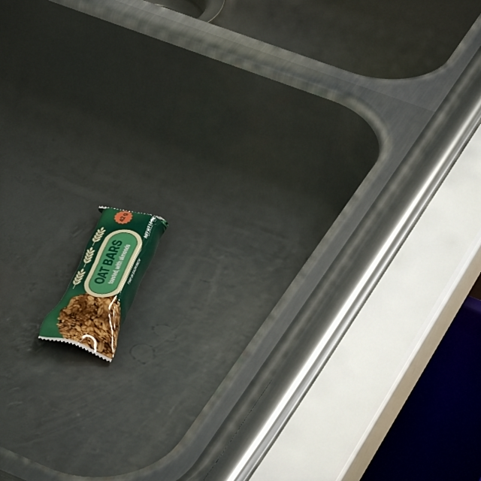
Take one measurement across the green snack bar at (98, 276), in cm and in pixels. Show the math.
True size ≈ 4.1 cm
Edge pixels: (77, 268), (136, 292)
Size in the image = sqrt((136 - 77)^2 + (292 - 268)^2) = 64 px
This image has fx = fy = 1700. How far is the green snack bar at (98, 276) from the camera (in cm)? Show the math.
Depth = focal length * true size / size in the image = 1700 * 4.1 / 64 = 108.9 cm
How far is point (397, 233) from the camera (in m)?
0.966
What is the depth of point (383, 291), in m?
0.936
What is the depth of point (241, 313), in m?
1.093
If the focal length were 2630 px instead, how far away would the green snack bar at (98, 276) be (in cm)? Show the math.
Depth = focal length * true size / size in the image = 2630 * 4.1 / 64 = 168.5 cm
